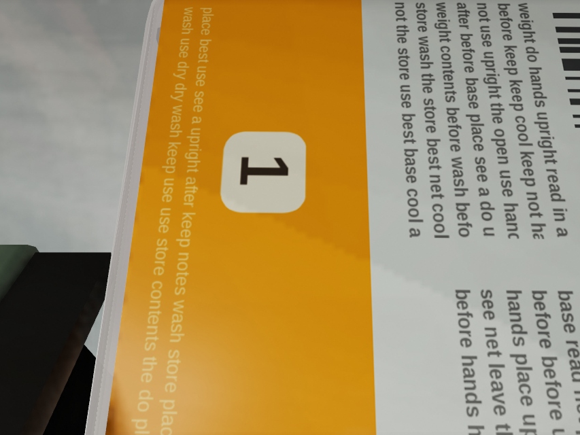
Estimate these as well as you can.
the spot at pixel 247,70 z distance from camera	7 cm
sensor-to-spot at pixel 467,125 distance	7 cm
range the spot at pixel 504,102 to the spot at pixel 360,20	2 cm
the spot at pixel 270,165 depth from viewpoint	7 cm
